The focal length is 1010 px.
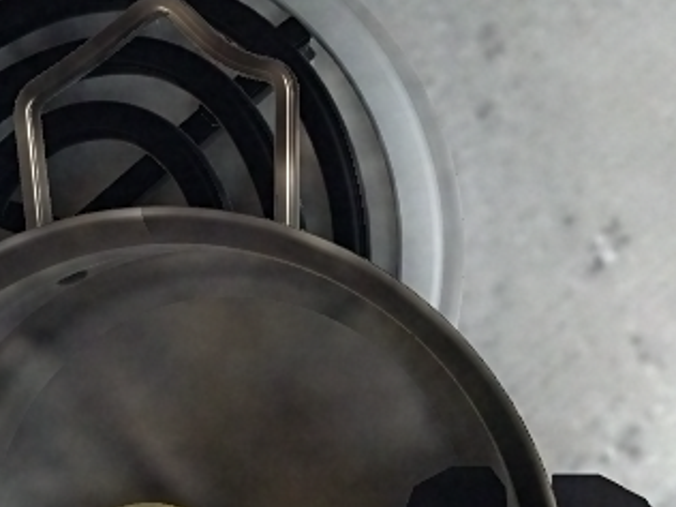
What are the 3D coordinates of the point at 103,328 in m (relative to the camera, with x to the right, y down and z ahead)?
(-0.035, 0.011, 0.159)

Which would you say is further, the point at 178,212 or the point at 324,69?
the point at 324,69

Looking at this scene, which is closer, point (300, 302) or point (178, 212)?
point (178, 212)

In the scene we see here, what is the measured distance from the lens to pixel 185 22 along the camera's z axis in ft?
0.43

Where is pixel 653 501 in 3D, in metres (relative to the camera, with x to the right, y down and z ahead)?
(0.057, 0.045, 0.179)

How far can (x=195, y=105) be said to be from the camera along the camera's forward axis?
187 mm

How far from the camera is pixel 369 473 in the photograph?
15.3 centimetres

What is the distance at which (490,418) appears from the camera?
4.80 inches

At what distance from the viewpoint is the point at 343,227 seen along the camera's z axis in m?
0.17

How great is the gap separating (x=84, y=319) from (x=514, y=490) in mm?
72

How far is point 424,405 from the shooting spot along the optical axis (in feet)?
0.50

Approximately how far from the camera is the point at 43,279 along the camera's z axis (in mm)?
136

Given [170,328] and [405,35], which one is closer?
[170,328]

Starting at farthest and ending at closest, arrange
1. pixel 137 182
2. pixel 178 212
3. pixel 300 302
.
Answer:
pixel 137 182 → pixel 300 302 → pixel 178 212

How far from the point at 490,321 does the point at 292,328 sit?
0.150 ft

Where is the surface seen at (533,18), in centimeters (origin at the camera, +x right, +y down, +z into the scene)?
(3.7, -4.4, 18.6)

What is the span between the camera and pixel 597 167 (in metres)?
0.18

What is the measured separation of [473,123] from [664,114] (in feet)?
0.12

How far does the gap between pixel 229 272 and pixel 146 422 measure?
2.6cm

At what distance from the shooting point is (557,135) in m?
0.18

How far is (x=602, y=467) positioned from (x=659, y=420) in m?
0.01

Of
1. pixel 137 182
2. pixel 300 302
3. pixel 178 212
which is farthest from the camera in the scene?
pixel 137 182

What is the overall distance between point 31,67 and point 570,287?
101mm
